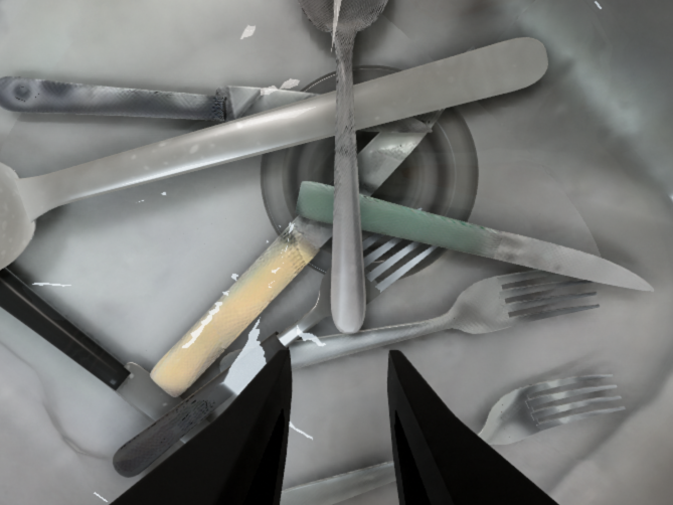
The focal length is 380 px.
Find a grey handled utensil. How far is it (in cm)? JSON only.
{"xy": [27, 93], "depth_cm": 16.1}
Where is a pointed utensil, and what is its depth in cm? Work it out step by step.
Position in the image: (575, 260)
Edge pixels: (552, 258), (641, 277)
Size in the image = √((641 − 552)² + (277 − 258)²) = 91 px
True size ≈ 3.7 cm
Depth = focal length × true size / size in the image = 380 × 3.7 / 91 = 15.5 cm
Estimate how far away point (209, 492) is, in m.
0.051
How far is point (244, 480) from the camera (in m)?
0.062
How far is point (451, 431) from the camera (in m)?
0.065
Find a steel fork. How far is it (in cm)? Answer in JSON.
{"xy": [355, 484], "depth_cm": 18.0}
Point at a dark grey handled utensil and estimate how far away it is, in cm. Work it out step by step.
Position in the image: (141, 465)
Edge pixels: (118, 473), (200, 415)
Size in the image = √((200 − 118)² + (473 − 415)²) = 100 px
True size ≈ 4.7 cm
Depth = focal length × true size / size in the image = 380 × 4.7 / 100 = 17.9 cm
